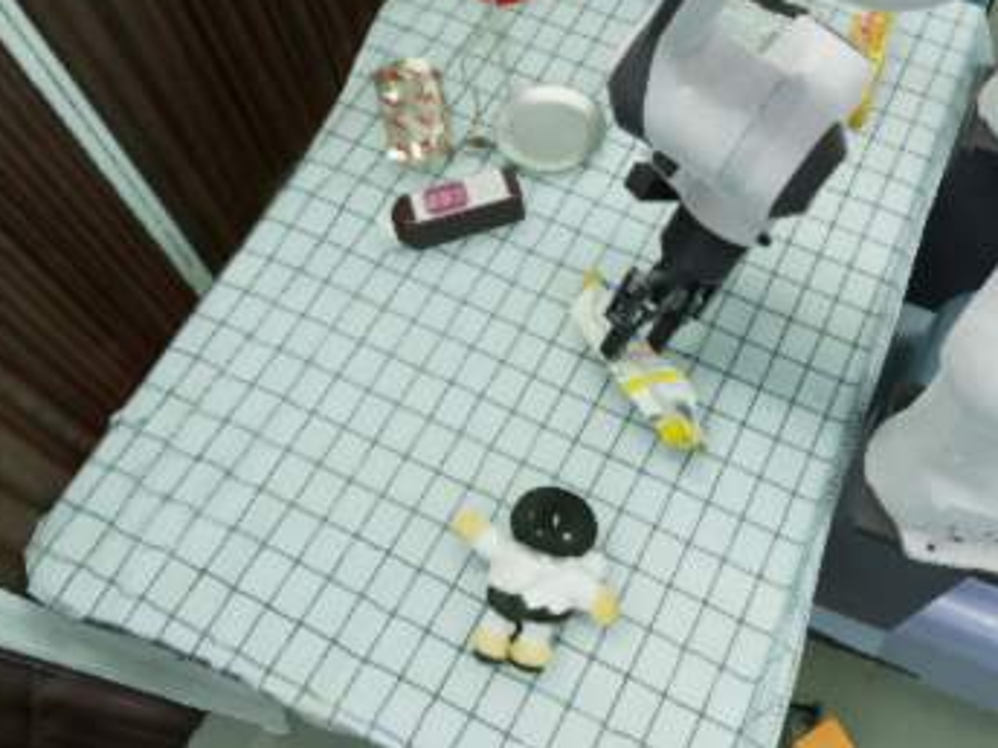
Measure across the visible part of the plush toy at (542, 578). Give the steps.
True size ≈ 11.1 cm
Edges: (487, 593), (606, 561)
Size in the image = √((606 - 487)² + (593 - 561)²) = 123 px
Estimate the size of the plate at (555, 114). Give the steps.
True size ≈ 13.2 cm
Edges: (493, 129), (605, 129)
Size in the image = 605 - 493 = 112 px
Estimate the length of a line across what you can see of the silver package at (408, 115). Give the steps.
True size ≈ 7.8 cm
Edges: (383, 121), (449, 107)
Size in the image = √((449 - 383)² + (121 - 107)²) = 67 px
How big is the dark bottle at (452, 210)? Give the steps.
True size ≈ 14.3 cm
Edges: (394, 228), (521, 191)
Size in the image = √((521 - 394)² + (228 - 191)²) = 132 px
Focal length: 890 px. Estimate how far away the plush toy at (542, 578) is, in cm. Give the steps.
Distance from the camera = focal length · true size / size in the image = 890 · 11.1 / 123 = 80.3 cm
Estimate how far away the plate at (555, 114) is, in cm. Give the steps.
Distance from the camera = focal length · true size / size in the image = 890 · 13.2 / 112 = 104.9 cm
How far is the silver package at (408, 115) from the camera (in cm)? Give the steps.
Distance from the camera = focal length · true size / size in the image = 890 · 7.8 / 67 = 103.6 cm
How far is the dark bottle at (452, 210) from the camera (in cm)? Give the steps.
Distance from the camera = focal length · true size / size in the image = 890 · 14.3 / 132 = 96.4 cm
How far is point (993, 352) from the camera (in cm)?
52.2
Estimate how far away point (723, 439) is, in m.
0.909
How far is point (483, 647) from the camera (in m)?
0.796
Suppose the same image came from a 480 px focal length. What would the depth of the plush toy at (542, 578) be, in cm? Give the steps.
Distance from the camera = focal length · true size / size in the image = 480 · 11.1 / 123 = 43.3 cm
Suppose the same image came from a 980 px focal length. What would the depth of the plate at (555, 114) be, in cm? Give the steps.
Distance from the camera = focal length · true size / size in the image = 980 · 13.2 / 112 = 115.5 cm
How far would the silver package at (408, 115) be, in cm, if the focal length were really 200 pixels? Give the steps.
Distance from the camera = focal length · true size / size in the image = 200 · 7.8 / 67 = 23.3 cm
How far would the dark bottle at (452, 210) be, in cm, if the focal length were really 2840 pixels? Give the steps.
Distance from the camera = focal length · true size / size in the image = 2840 · 14.3 / 132 = 307.7 cm
